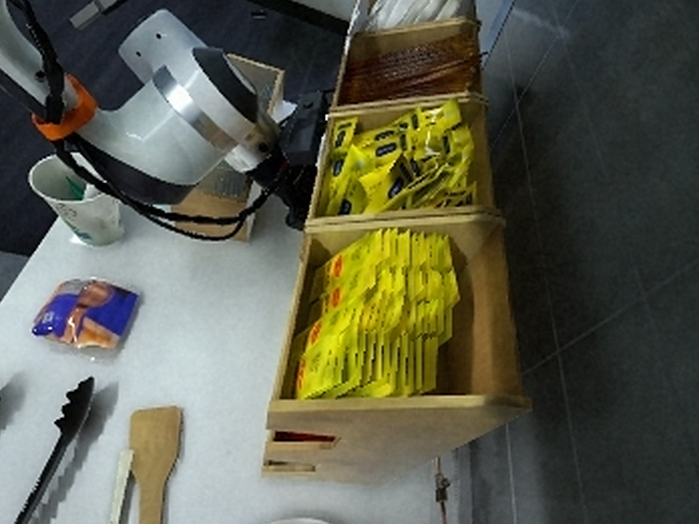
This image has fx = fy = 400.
The mustard sachets at pixel 416,290 have a depth from the camera of 30.5 cm.
The depth of the wooden utensil at pixel 147,444 is 51.9 cm.
The camera's distance to the yellow sachet at pixel 356,259 comes out to 33.7 cm.
Between the surface at 282,175 and the surface at 31,15, the one that comes first in depth is the surface at 31,15.
Depth-wise, of the surface at 240,378 and the surface at 647,346, the nearer is the surface at 647,346.
The surface at 627,223 has a depth from the camera of 29.6 cm.
Going straight from the wooden utensil at pixel 147,444 to the surface at 673,484 covers 55.3 cm.
The surface at 685,237 lies at roughly 23.8 cm from the camera.
